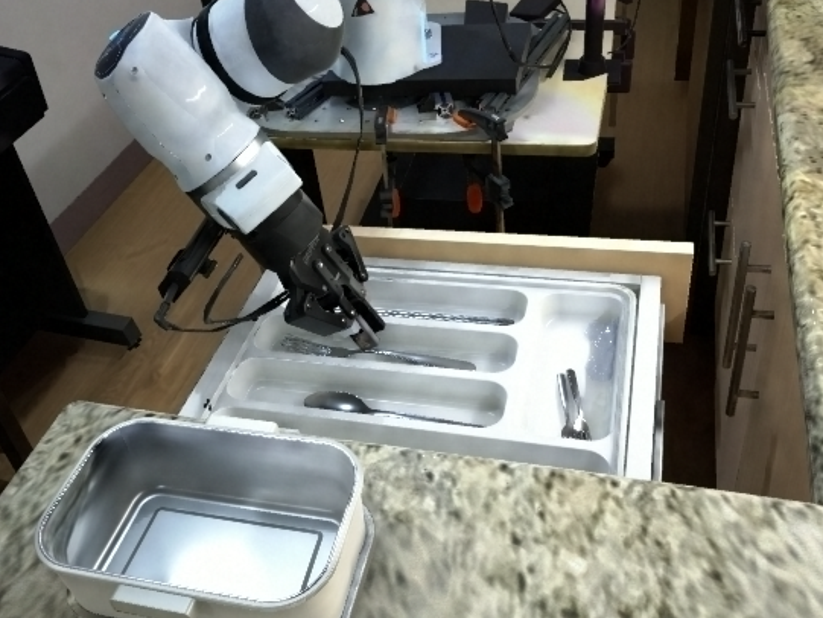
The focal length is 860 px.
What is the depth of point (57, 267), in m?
2.038
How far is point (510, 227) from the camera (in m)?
2.083
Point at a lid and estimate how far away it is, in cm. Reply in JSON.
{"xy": [352, 603], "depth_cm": 51.1}
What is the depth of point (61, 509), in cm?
53.3
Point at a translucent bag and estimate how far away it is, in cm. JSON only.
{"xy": [598, 370], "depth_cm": 80.1}
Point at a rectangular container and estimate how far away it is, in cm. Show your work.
Position in the image: (224, 548)
Edge pixels: (39, 518), (363, 518)
Apparent size = 363 - 39 = 324 px
Physical size ≈ 19.8 cm
Depth = focal length · physical size / apparent size = 860 · 19.8 / 324 = 52.6 cm
